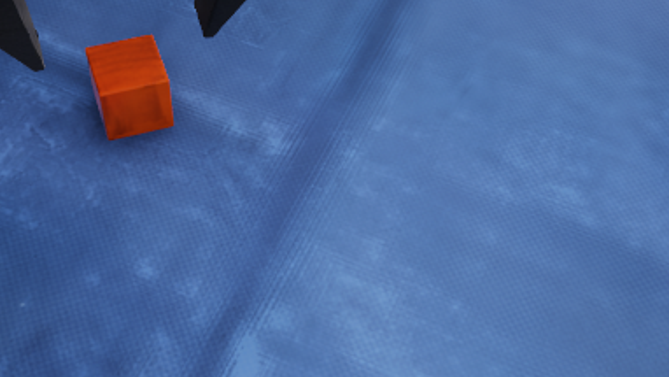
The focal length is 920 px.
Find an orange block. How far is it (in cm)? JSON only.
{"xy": [128, 79], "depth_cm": 32.6}
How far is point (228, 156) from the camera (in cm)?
34.1
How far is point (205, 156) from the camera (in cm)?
34.1
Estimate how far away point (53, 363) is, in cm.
29.4
